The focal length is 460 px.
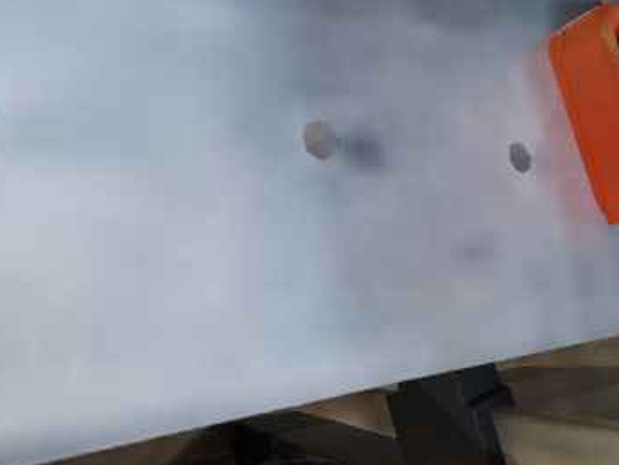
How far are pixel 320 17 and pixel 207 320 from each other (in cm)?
4.6

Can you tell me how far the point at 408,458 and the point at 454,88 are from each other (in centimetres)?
13.6

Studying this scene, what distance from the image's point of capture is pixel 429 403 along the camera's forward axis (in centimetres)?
14.7

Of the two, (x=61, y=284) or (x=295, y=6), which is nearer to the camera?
(x=61, y=284)

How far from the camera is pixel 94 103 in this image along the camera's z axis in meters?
0.049

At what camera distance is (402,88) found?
72 mm

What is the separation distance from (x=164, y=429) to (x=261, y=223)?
25 mm

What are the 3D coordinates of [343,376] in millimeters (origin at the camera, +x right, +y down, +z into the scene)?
(4, 18, 56)

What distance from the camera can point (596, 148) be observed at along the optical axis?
0.088 meters

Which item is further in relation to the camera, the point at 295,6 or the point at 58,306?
the point at 295,6

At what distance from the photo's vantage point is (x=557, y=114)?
0.296 ft

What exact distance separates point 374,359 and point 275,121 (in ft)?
0.109

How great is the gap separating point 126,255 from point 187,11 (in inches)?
1.23

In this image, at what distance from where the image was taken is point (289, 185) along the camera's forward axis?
5.8 cm

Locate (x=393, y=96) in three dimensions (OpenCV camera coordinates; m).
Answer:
(0.013, -0.020, 0.070)

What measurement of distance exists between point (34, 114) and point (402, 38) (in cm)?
5.4

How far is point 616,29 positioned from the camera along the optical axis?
9.0 centimetres

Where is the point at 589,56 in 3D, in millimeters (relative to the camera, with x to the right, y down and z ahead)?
(51, -32, 87)

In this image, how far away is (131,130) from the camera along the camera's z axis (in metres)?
0.050

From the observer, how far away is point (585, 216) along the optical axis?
0.088 m
